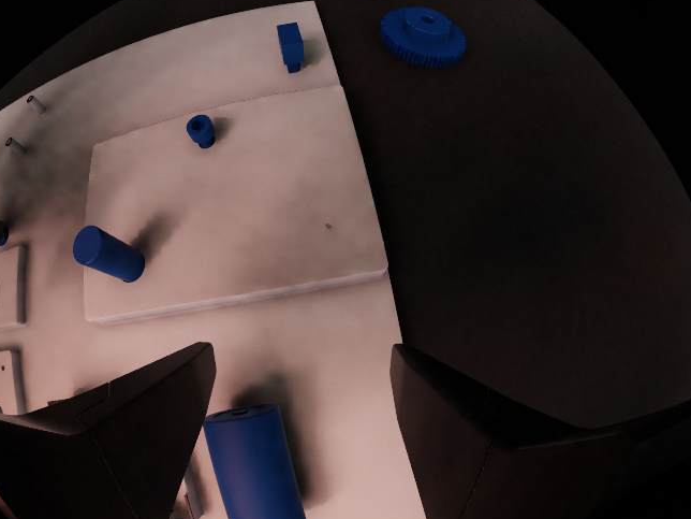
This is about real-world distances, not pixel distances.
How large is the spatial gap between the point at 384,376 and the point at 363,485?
2.11 inches

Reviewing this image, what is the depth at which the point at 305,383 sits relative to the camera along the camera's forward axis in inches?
5.73

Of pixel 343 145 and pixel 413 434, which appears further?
pixel 343 145

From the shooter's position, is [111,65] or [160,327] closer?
[160,327]

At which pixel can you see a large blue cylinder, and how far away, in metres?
(256, 502), 0.102 metres

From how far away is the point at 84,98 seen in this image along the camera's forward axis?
181mm

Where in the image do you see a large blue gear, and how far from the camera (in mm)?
(415, 37), 195 mm

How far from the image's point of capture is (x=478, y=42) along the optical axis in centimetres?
21.7

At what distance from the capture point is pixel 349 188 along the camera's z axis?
155 mm

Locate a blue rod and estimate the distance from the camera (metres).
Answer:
[108, 251], 0.111 metres

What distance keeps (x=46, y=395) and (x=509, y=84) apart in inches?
14.29

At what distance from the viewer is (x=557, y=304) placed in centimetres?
16.9

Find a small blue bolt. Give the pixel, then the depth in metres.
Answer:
(197, 125), 0.148 metres

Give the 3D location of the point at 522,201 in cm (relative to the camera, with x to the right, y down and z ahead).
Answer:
(10.5, -3.5, 18.3)

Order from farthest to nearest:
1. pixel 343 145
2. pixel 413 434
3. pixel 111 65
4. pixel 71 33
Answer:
pixel 71 33, pixel 111 65, pixel 343 145, pixel 413 434

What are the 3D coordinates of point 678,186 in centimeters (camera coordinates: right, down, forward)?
(30.7, -7.1, 20.4)

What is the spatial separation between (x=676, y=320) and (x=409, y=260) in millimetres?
227

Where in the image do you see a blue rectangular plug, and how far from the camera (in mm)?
[293,59], 175 mm

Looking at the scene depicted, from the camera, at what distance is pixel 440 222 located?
0.576ft

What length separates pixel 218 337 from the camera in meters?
0.148

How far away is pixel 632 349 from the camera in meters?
0.165

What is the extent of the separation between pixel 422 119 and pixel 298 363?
154 millimetres
